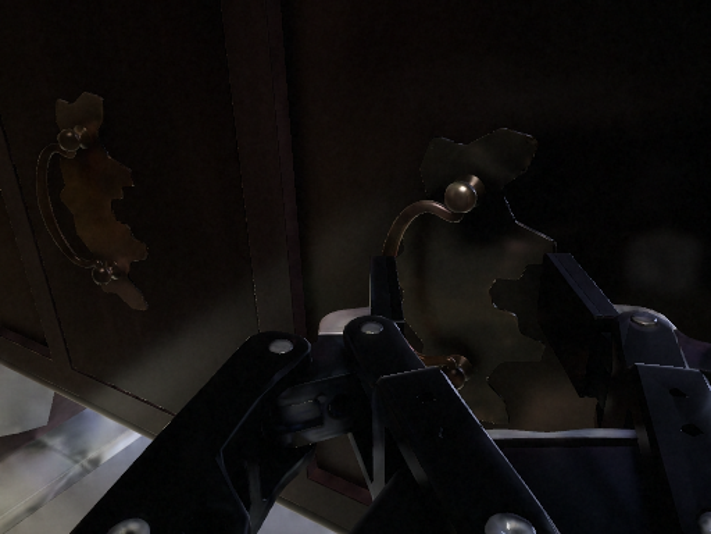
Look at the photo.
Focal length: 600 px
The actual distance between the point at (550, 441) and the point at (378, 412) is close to 28 mm.
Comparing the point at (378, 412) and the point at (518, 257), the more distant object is the point at (518, 257).
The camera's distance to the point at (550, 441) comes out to 93 mm.
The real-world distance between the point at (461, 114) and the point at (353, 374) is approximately 85 mm.
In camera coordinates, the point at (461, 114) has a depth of 167 mm.
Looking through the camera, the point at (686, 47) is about 134 mm away.
